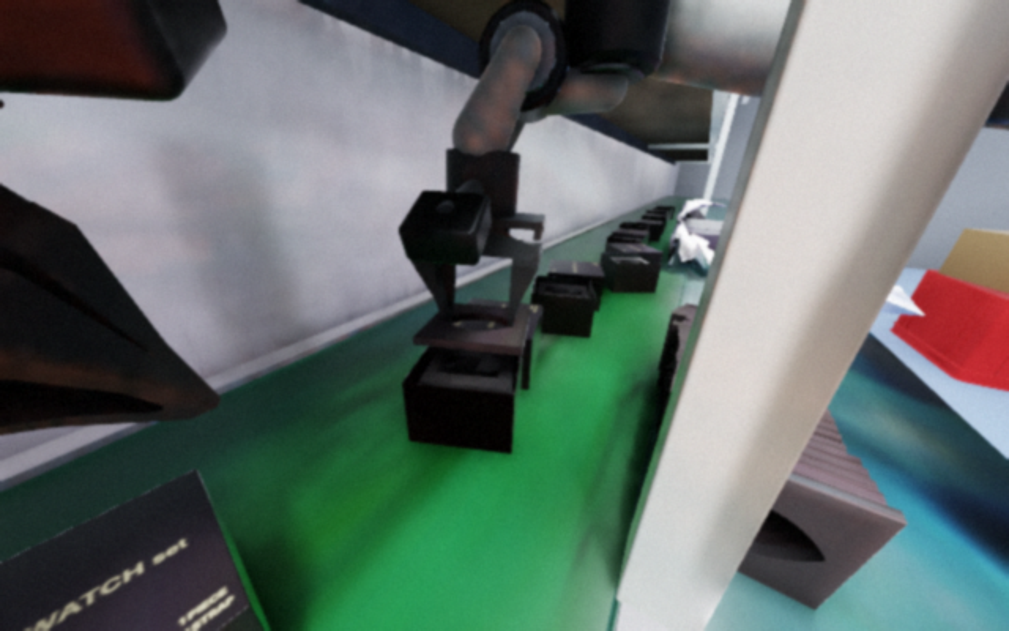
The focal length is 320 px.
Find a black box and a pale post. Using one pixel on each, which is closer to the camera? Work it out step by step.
Black box: pixel (459, 417), depth ≈ 26.7 cm
Pale post: pixel (801, 234), depth ≈ 9.3 cm
Depths: 9.3 < 26.7
Closer: pale post
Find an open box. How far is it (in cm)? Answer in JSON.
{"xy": [562, 324], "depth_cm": 47.7}
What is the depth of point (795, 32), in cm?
8.2
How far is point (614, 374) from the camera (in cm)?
39.6
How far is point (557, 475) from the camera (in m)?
0.261
